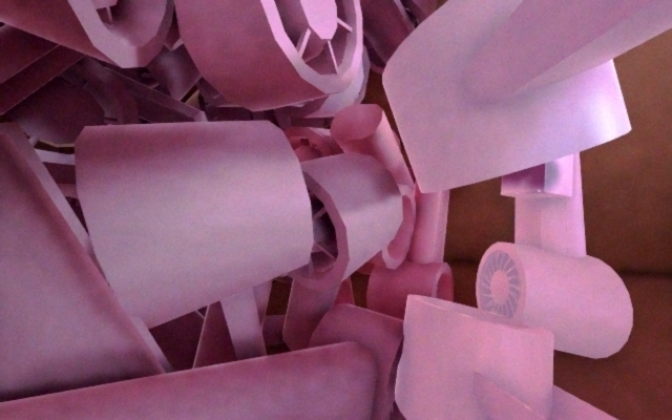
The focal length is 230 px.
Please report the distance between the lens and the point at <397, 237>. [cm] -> roughly 18.4cm
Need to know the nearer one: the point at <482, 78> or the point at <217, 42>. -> the point at <482, 78>
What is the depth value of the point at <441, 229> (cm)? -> roughly 18.4cm
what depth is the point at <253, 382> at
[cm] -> roughly 6.1cm
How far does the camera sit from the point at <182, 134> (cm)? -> roughly 6.0cm
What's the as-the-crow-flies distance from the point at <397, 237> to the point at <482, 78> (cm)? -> roughly 14.1cm
